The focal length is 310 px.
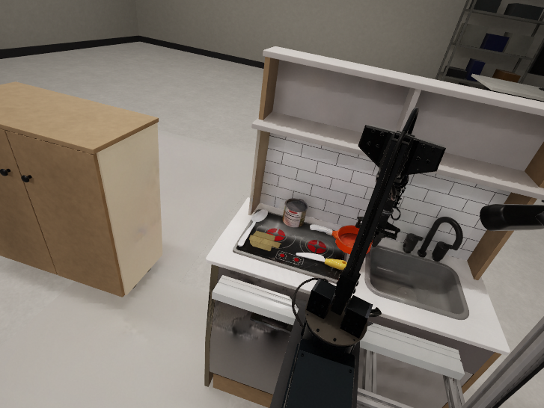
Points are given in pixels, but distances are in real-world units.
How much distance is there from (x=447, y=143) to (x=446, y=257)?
336 mm

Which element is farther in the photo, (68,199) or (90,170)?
(68,199)

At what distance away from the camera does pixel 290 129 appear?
0.70 meters

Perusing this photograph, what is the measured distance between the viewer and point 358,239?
0.42 metres

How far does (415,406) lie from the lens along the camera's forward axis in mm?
808

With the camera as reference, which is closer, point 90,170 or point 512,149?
point 512,149

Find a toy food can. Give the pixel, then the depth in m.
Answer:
(292, 207), 0.851 m

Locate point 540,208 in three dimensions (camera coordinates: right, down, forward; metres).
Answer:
(0.301, 0.005, 0.328)

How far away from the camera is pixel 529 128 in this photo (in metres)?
0.63

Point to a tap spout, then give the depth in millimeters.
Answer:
(437,224), 771 millimeters

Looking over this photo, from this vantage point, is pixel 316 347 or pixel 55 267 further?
pixel 55 267

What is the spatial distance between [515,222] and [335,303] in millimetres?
256

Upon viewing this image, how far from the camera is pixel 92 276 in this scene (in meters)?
1.22

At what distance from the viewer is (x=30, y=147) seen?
3.087 ft

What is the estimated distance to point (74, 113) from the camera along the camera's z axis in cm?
104.3

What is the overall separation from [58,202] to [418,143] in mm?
1103

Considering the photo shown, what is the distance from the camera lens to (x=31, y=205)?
1092 millimetres

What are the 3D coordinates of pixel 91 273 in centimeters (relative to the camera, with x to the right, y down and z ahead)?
(-68.0, 26.0, 121.0)

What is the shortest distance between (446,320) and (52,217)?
1233mm
